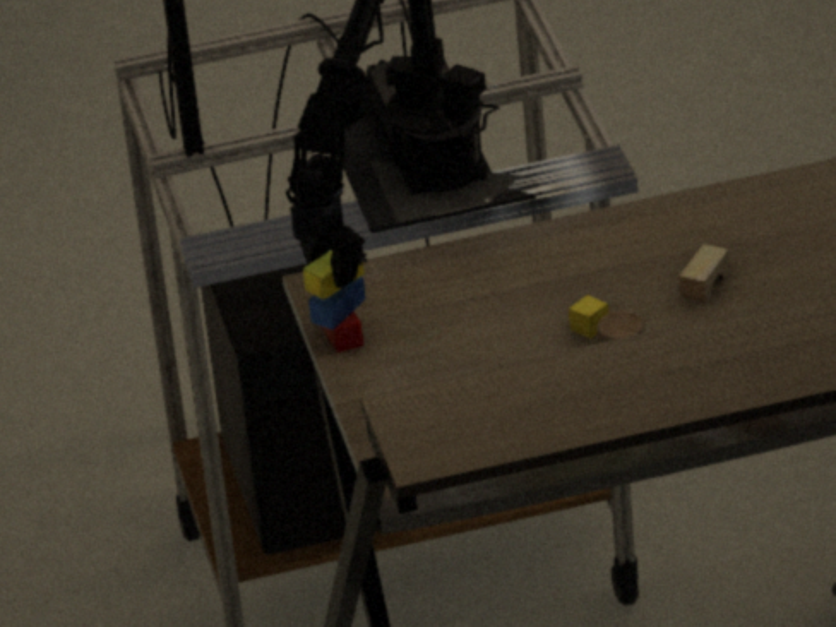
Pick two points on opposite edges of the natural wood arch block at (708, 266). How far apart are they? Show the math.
Actual size ~ 6.8 cm
Endpoints: (686, 298), (722, 248)
Size in pixels = sqrt((722 - 686)**2 + (298 - 248)**2) = 62 px
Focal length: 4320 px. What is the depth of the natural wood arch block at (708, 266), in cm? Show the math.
Depth = focal length * actual size / size in pixels = 4320 * 6.8 / 62 = 473.8 cm
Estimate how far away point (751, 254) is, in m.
4.589
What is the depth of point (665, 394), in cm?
419.7
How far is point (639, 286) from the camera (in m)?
4.562
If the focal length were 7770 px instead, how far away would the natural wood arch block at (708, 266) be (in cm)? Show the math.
Depth = focal length * actual size / size in pixels = 7770 * 6.8 / 62 = 852.2 cm
